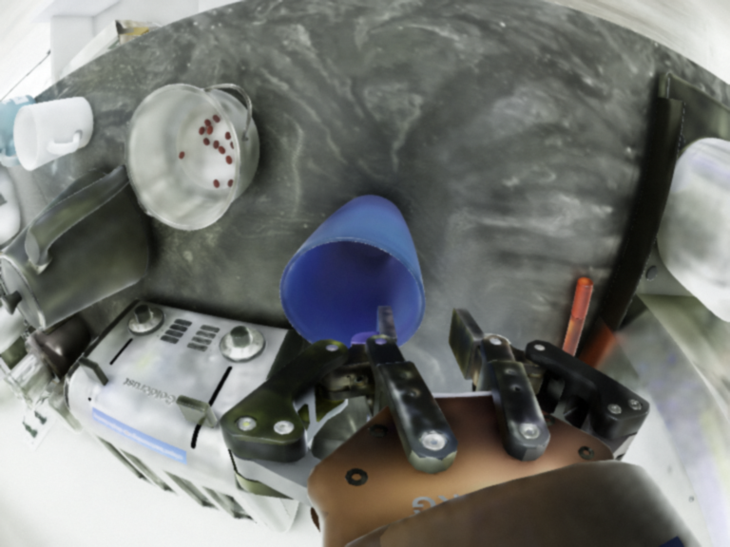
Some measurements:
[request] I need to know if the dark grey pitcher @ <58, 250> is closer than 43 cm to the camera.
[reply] Yes
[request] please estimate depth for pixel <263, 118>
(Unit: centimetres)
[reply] 24.2 cm
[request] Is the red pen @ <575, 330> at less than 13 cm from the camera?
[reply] No
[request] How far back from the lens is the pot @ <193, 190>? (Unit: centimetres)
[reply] 27.9 cm
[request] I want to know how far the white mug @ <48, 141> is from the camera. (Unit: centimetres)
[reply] 18.9 cm
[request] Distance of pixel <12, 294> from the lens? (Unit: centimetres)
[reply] 17.4 cm
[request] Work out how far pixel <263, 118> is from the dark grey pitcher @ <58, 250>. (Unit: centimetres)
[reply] 23.5 cm
